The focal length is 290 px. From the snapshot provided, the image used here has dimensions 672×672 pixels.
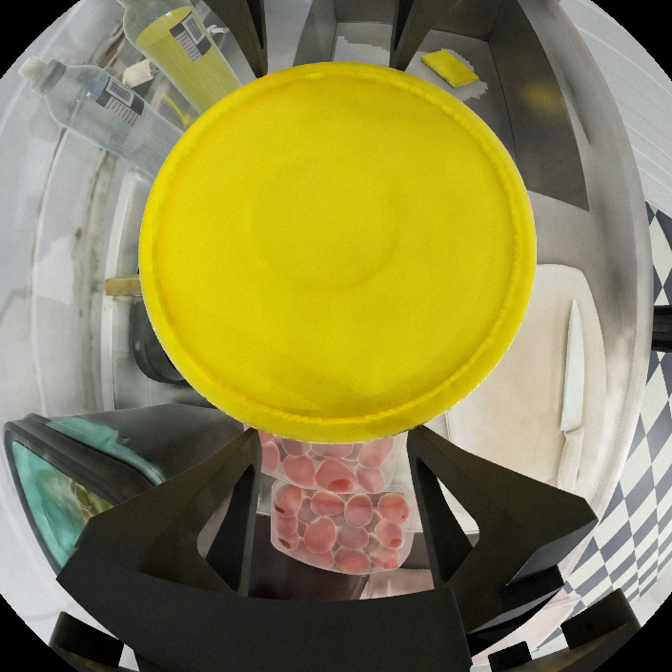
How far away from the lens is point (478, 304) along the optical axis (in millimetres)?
97

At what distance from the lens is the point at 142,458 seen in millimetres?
118

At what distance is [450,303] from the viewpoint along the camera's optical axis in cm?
9.8

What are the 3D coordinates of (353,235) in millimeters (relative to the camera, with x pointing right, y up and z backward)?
(6, 36, -100)

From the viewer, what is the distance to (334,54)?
17.37 inches

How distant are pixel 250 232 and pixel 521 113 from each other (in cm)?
62.0

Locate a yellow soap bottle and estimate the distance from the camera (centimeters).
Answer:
(211, 79), 17.5 centimeters

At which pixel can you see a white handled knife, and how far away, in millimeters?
(568, 411), 253 millimeters

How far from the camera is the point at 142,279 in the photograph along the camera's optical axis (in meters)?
0.102

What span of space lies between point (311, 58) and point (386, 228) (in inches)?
19.08

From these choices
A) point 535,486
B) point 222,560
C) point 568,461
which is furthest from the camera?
point 568,461

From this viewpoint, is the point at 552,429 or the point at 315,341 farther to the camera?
the point at 552,429

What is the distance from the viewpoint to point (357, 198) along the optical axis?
9.8 centimetres

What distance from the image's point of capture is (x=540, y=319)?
0.258 meters

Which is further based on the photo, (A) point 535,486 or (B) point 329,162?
(B) point 329,162

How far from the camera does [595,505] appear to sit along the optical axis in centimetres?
26.5

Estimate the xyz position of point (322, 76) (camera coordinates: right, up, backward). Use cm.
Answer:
(-0.6, 11.5, -9.3)

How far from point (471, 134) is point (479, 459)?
4.76 inches

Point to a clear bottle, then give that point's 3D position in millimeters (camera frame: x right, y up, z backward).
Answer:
(128,118), at (-165, 173, -143)

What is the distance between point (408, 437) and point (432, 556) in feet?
0.160

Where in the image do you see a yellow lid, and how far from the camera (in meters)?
(348, 230), 0.100 meters
